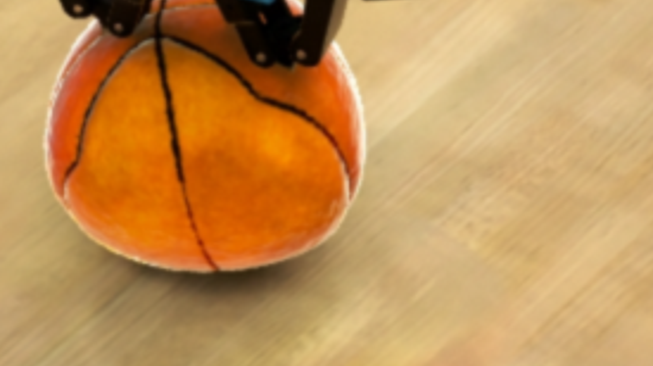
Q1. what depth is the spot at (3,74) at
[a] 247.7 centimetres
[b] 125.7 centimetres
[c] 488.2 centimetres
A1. b

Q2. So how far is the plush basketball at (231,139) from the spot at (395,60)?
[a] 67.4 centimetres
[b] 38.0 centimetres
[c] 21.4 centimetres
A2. c

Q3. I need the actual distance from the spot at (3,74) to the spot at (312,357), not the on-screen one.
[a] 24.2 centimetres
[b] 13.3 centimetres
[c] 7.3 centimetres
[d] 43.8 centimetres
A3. a

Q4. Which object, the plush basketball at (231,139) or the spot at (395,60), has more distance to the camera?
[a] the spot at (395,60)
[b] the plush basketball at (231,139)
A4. a

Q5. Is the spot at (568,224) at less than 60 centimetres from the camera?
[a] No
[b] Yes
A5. a

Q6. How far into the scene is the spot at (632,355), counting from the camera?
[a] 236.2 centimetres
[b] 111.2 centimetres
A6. b

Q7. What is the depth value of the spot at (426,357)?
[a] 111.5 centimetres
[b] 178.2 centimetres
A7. a

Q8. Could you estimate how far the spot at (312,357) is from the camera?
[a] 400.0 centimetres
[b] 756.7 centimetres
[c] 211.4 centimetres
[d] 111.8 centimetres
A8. d

